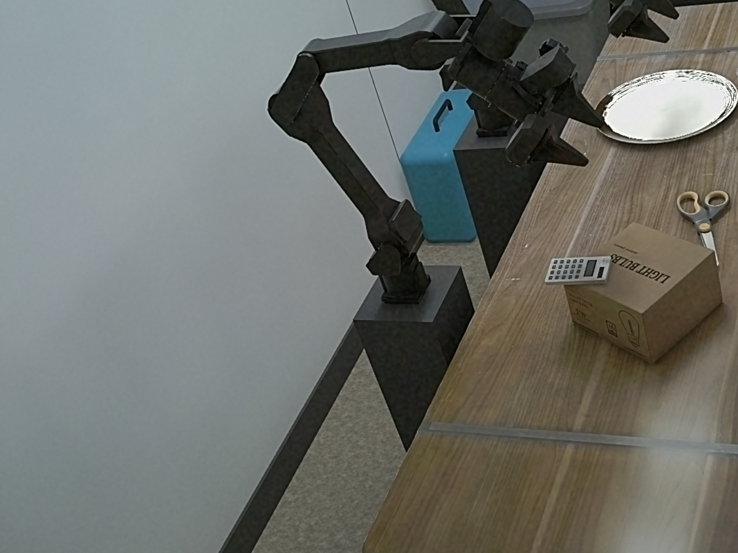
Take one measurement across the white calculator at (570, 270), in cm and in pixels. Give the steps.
Real span ≈ 8.7 cm
Opposite edges: (547, 271), (609, 269)
Span in pixels = √((609 − 547)² + (271 − 269)²) = 62 px
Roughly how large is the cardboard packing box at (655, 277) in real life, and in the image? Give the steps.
Real span ≈ 18.5 cm
Opposite edges: (595, 333), (693, 243)
Span in pixels = √((693 − 595)² + (333 − 243)²) = 133 px
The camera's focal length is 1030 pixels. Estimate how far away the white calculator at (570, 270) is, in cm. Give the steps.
Depth = focal length × real span ÷ span in pixels = 1030 × 8.7 ÷ 62 = 144.5 cm
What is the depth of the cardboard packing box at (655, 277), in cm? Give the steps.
Depth = focal length × real span ÷ span in pixels = 1030 × 18.5 ÷ 133 = 143.3 cm
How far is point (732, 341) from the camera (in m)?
1.375
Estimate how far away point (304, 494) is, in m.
2.577
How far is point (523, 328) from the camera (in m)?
1.507
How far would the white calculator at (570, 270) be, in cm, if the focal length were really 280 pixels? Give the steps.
Depth = focal length × real span ÷ span in pixels = 280 × 8.7 ÷ 62 = 39.3 cm
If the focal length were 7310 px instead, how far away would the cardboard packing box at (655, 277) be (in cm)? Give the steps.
Depth = focal length × real span ÷ span in pixels = 7310 × 18.5 ÷ 133 = 1016.8 cm
